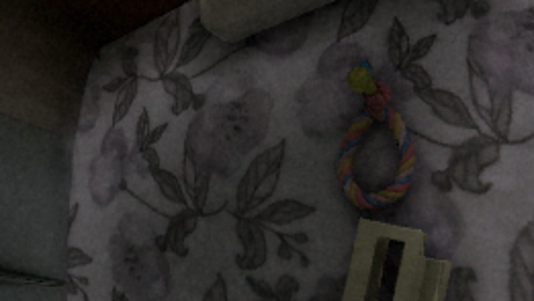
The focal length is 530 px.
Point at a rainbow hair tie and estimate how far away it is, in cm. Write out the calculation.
Position in the image: (361, 82)
Endpoints: (370, 210), (385, 84)
Span in the image = sqrt((385 - 370)**2 + (210 - 84)**2) = 127 px
True span ~ 7.0 cm
Depth = focal length * true span / span in the image = 530 * 7.0 / 127 = 29.2 cm
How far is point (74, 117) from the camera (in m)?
0.462
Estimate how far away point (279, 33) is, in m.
0.353
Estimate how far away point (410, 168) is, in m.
0.286
